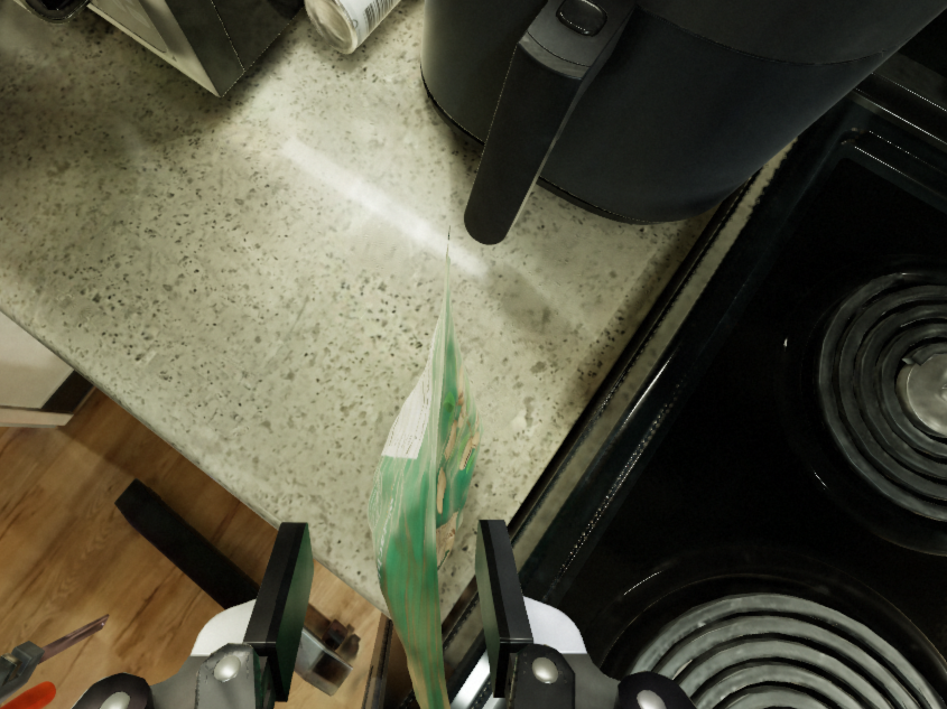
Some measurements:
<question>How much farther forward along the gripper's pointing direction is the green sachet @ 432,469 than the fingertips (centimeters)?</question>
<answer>1.3 centimeters</answer>
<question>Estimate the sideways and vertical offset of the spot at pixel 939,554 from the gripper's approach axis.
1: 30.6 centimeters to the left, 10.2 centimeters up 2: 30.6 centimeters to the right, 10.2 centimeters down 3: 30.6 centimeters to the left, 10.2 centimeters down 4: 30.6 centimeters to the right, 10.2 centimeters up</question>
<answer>2: 30.6 centimeters to the right, 10.2 centimeters down</answer>
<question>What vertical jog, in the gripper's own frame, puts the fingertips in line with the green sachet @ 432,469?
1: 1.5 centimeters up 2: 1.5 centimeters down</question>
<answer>1: 1.5 centimeters up</answer>
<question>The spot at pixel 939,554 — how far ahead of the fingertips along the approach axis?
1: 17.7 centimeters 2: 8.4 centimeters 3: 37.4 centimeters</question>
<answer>2: 8.4 centimeters</answer>
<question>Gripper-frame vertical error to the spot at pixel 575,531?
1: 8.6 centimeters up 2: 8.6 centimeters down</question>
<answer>2: 8.6 centimeters down</answer>
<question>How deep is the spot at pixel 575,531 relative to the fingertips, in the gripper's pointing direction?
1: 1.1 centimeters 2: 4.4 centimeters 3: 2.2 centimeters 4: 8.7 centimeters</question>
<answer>4: 8.7 centimeters</answer>
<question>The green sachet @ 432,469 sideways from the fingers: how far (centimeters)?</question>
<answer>1.2 centimeters to the right</answer>
